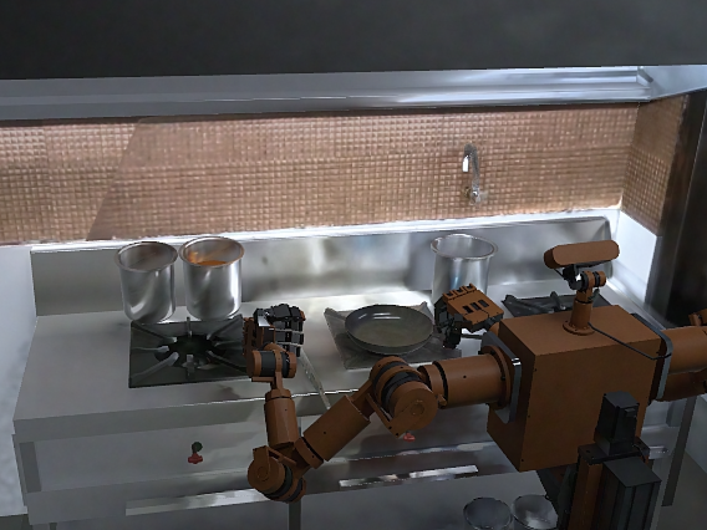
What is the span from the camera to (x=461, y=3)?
191.4cm

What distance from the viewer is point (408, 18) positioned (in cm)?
190.2

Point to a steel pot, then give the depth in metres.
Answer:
(207, 289), 2.700 metres

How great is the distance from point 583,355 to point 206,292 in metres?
1.341

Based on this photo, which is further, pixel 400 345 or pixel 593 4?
pixel 400 345

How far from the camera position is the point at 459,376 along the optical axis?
1746mm

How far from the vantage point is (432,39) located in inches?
76.12

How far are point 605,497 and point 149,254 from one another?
5.493 feet

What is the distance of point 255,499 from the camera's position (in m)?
2.510

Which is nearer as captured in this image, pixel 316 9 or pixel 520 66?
pixel 316 9

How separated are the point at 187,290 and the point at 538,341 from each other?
4.408 feet

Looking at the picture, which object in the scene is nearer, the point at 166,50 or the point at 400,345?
the point at 166,50

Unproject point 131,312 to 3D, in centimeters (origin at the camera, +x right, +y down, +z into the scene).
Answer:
(-72.0, 15.5, 272.2)

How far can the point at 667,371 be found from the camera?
6.105ft

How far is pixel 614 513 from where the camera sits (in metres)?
1.717

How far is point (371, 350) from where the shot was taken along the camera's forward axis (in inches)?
101.22

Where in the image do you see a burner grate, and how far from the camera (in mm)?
(145, 335), 2682 mm

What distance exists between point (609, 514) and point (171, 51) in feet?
4.343

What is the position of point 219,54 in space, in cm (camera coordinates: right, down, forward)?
(-29.1, -45.8, 184.3)

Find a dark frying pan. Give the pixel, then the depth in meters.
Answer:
(361,324), 2.746 meters
